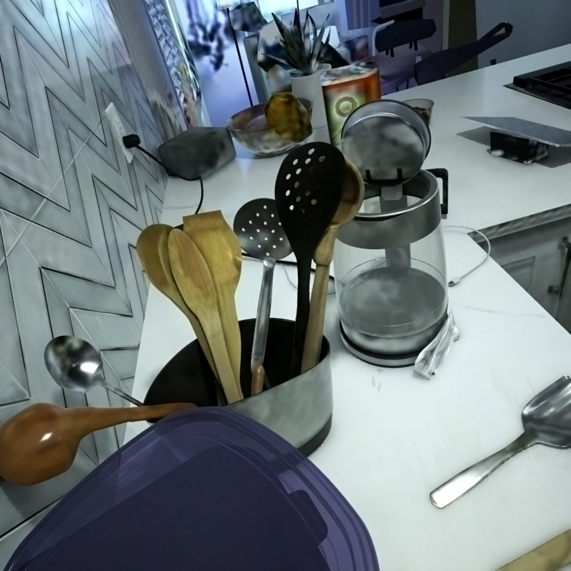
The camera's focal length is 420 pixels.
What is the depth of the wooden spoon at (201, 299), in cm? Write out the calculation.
Actual size: about 20.5 cm
Opposite edges: (173, 229), (240, 396)
Size in the image = sqrt((240 - 173)^2 + (396 - 229)^2) = 180 px
Depth = focal length * actual size / size in the image = 420 * 20.5 / 180 = 47.8 cm
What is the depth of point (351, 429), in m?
0.534
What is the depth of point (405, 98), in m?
1.482
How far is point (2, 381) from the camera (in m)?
0.393
